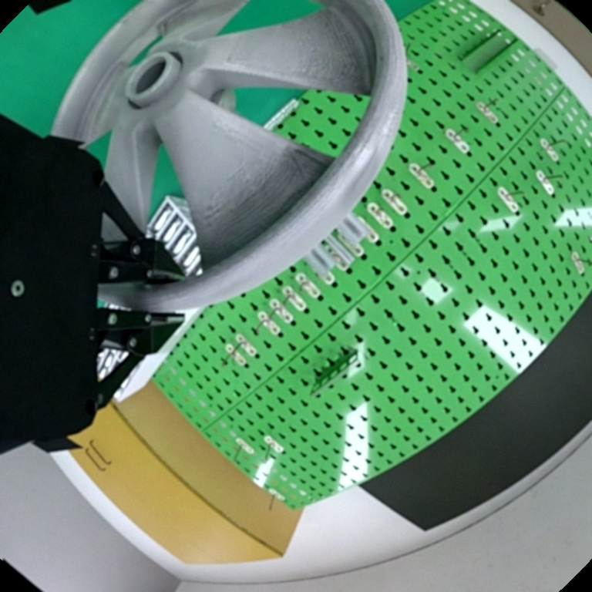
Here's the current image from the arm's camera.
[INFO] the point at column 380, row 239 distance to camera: 62.8 centimetres
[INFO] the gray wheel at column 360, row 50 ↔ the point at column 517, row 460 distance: 130.1 centimetres
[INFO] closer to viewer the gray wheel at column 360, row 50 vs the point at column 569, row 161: the gray wheel at column 360, row 50
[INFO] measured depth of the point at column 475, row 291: 59.2 centimetres
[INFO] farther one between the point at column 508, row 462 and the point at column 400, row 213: the point at column 508, row 462
